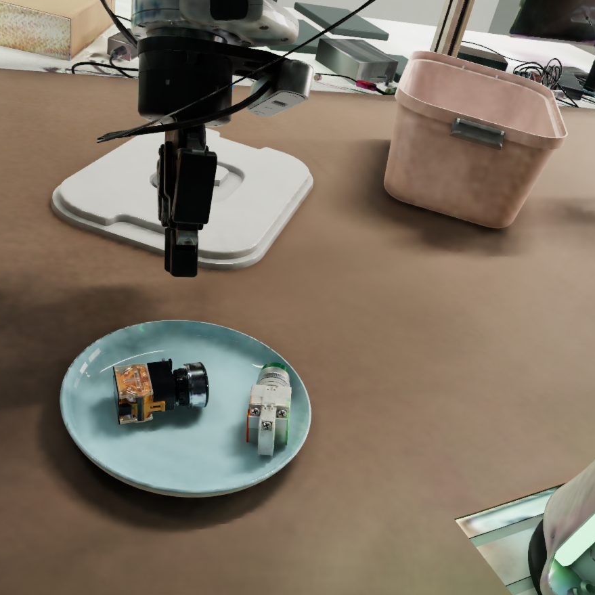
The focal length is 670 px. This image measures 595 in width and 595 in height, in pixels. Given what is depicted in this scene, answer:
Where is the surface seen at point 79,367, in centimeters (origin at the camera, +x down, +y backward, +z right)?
(5.3, -50.8, -16.4)

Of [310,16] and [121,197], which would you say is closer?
[121,197]

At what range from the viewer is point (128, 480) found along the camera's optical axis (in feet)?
1.395

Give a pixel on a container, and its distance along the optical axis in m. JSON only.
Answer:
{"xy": [453, 131], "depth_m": 0.813}

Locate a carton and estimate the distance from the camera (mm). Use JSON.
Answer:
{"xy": [1, 15], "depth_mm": 1124}

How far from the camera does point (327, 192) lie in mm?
908

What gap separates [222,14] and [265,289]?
0.272 meters

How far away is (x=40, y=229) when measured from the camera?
27.02 inches

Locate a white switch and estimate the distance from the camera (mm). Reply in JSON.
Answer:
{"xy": [275, 388], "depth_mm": 504}

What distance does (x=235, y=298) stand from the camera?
2.150ft

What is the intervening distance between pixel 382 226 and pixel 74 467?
52.3 centimetres

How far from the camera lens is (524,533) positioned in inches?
19.15

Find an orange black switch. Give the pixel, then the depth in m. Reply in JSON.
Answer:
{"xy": [145, 395], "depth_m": 0.477}

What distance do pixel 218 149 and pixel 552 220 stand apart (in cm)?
50.3

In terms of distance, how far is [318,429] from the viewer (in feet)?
1.735

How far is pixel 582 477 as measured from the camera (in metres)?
0.453

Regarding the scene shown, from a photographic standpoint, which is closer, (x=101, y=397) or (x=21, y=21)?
(x=101, y=397)

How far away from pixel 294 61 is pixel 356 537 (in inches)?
13.97

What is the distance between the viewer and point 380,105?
51.01 inches

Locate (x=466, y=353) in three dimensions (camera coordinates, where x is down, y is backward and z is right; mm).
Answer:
(56, -659, 167)
